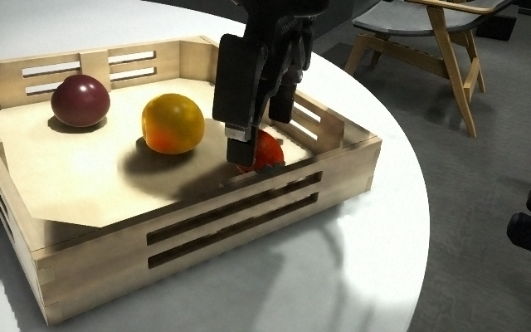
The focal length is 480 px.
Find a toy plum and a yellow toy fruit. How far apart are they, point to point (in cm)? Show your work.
Toy plum: pixel (80, 100), depth ≈ 44.4 cm
Yellow toy fruit: pixel (172, 127), depth ≈ 41.4 cm
Gap across the image ≈ 9.6 cm
Depth gap = 44.4 − 41.4 = 3.0 cm
Distance = √(gap across the image² + depth gap²) = √(9.6² + 3.0²) = 10.1 cm
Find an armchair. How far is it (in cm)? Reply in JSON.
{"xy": [431, 15], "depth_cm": 210.3}
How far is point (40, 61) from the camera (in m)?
0.49
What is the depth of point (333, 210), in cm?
40.3
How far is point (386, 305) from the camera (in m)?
0.32
